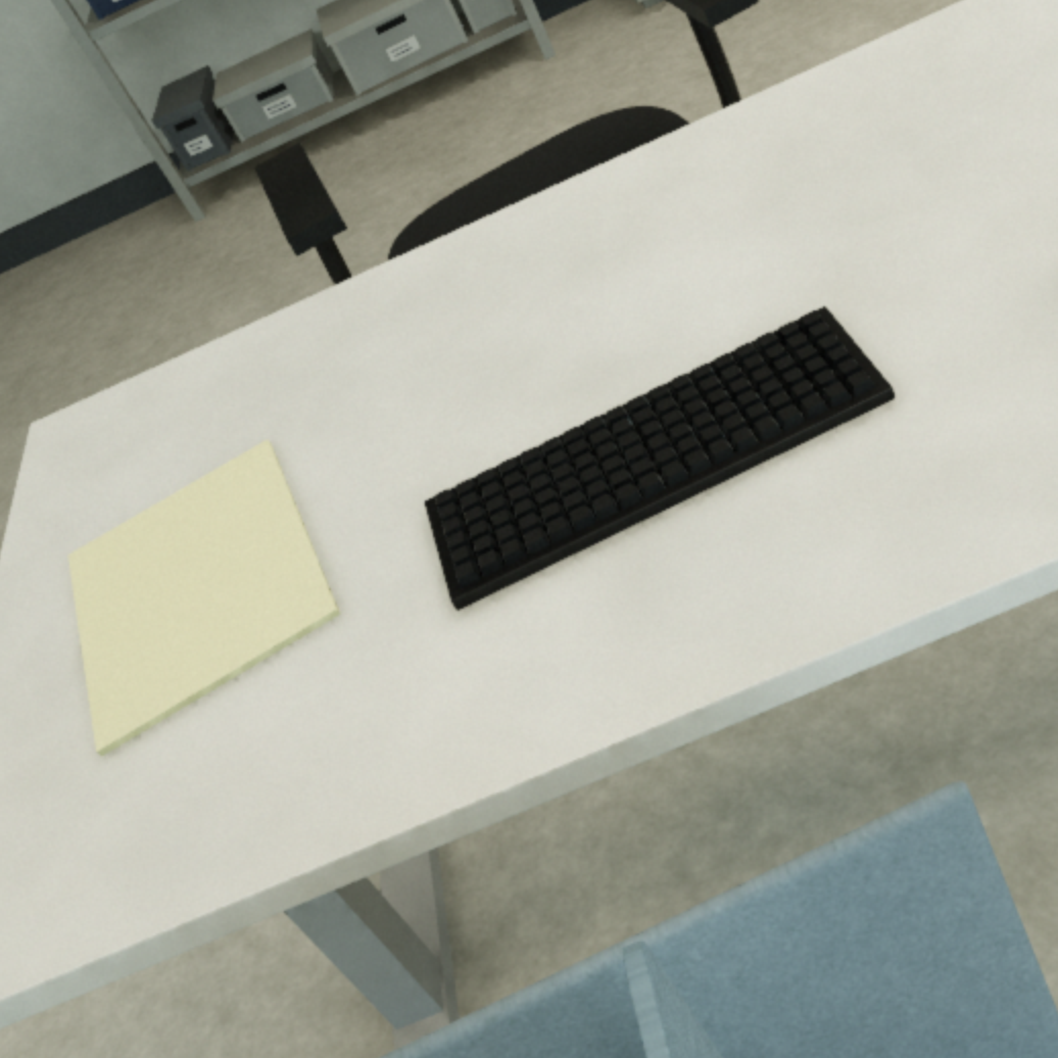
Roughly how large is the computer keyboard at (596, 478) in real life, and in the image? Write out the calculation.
Actual size: about 35.5 cm
Edges: (439, 555), (861, 351)
Size in pixels = sqrt((861 - 439)^2 + (555 - 351)^2) = 469 px
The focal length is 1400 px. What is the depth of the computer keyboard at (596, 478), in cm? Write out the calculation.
Depth = focal length * actual size / size in pixels = 1400 * 35.5 / 469 = 106.0 cm
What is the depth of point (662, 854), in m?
1.70
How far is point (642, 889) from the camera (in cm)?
167.3
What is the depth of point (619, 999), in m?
0.69
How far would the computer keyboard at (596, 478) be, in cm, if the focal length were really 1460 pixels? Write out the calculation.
Depth = focal length * actual size / size in pixels = 1460 * 35.5 / 469 = 110.5 cm
